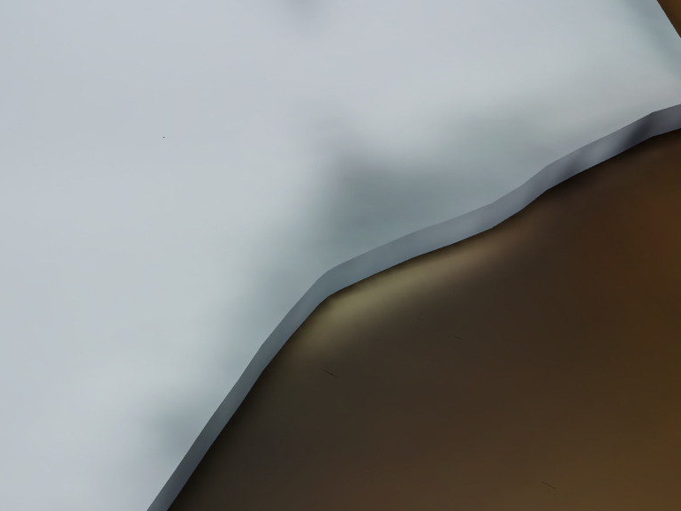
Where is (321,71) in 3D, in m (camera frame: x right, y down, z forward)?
(-0.005, -0.053, 0.759)

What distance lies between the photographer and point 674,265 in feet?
2.32

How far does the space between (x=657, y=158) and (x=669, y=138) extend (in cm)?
1.0

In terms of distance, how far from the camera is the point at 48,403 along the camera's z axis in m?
0.66

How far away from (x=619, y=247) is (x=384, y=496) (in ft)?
0.37

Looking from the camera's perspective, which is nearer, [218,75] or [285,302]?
[285,302]

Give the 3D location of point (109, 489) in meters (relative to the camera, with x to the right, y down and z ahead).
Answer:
(-0.055, 0.056, 0.635)

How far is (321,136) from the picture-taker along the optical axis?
2.415 ft

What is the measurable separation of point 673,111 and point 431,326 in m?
0.11

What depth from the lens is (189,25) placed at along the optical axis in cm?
77.6

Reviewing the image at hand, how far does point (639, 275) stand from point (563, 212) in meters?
0.03

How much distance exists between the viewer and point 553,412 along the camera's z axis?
2.185ft

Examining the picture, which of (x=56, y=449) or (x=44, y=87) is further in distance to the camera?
(x=44, y=87)

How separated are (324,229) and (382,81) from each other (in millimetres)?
67

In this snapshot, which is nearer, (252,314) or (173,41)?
(252,314)

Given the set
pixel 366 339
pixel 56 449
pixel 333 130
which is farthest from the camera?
pixel 333 130

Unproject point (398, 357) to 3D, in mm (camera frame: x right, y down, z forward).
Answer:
(15, 26, 682)

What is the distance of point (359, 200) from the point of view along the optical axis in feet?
2.35

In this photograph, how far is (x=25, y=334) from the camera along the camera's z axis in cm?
67.7

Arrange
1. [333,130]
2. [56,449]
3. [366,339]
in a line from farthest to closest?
[333,130], [366,339], [56,449]

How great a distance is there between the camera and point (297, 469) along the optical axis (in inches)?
25.68

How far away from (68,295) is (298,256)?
6.1 cm

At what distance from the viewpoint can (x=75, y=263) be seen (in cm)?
69.7
